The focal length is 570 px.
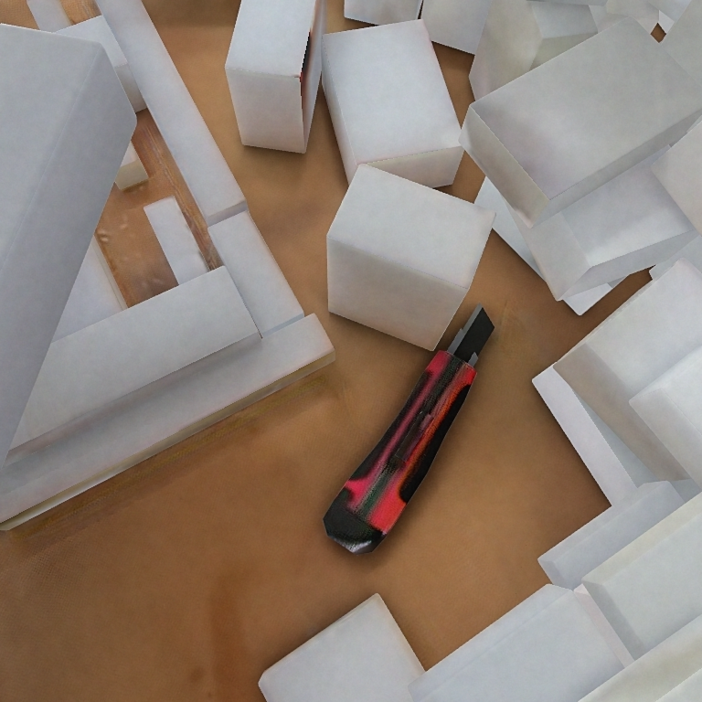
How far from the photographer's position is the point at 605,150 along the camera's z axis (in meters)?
0.297

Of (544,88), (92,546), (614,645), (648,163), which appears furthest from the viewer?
(92,546)

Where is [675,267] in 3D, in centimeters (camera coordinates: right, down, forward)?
(18.4, -4.7, 32.3)

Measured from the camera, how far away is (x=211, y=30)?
0.481 m

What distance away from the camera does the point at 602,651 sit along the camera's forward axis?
23.6 cm

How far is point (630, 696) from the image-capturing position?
0.208m

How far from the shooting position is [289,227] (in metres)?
0.429

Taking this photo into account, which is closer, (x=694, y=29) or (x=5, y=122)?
(x=5, y=122)

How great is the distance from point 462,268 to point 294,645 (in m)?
0.246

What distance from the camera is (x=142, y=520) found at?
36.5 centimetres

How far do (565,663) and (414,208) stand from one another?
8.89 inches

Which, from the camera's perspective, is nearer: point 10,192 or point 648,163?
point 10,192

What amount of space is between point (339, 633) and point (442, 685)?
0.107 m

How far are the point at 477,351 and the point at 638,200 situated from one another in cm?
13.5

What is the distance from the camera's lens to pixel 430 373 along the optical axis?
0.383 metres

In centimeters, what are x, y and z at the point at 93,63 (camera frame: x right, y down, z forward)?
(-11.1, -12.4, 24.5)

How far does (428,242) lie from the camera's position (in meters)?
0.303
